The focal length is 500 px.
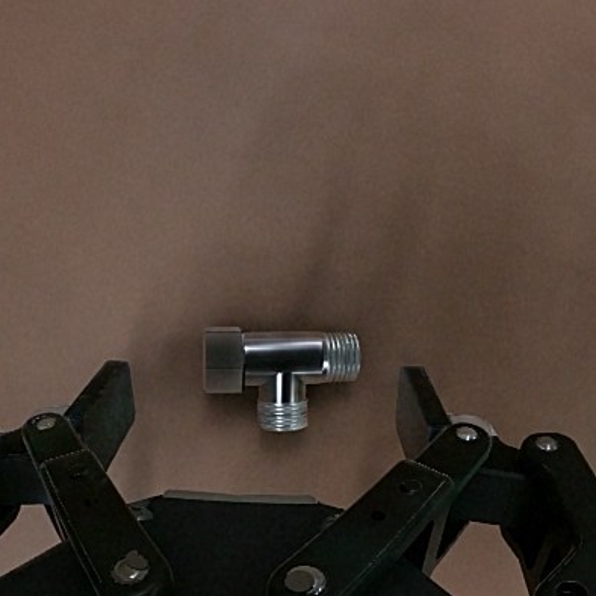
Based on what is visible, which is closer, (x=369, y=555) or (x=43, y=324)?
(x=369, y=555)

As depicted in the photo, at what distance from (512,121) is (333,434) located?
0.17 metres

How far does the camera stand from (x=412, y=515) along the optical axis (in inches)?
3.01

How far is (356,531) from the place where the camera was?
0.239 feet

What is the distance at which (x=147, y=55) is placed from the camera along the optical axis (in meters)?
0.21

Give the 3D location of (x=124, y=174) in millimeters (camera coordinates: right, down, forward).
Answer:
(-74, -53, 199)

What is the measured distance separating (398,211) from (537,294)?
0.257 ft

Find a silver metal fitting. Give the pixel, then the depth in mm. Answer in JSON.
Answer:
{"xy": [280, 371], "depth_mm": 177}

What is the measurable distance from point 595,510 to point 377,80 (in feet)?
0.67

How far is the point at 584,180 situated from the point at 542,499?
19.4 cm

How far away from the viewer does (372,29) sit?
22.2 cm

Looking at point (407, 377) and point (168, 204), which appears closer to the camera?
point (407, 377)

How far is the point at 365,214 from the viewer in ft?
0.69

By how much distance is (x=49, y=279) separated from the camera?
191 mm

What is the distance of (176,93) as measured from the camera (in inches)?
8.12

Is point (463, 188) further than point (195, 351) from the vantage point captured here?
Yes

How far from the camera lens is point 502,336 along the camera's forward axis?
21.2 cm

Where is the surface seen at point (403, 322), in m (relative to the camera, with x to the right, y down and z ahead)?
(0.044, 0.011, 0.207)
